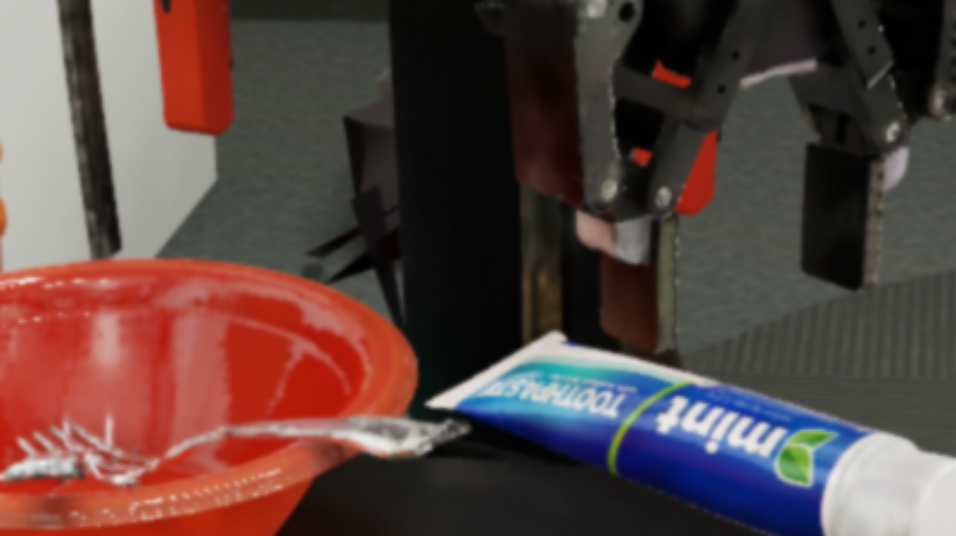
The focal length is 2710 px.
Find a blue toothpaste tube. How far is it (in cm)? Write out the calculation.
Position in the image: (928, 496)
Endpoints: (698, 507), (736, 386)
Span in pixels = sqrt((736 - 698)**2 + (507 - 386)**2) = 127 px
Physical span ~ 3.4 cm
Depth = focal length * physical span / span in pixels = 2710 * 3.4 / 127 = 72.6 cm
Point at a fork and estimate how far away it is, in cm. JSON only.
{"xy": [411, 435], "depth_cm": 63.8}
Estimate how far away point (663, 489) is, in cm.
73.4
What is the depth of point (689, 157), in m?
0.68
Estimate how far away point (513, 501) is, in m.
0.75
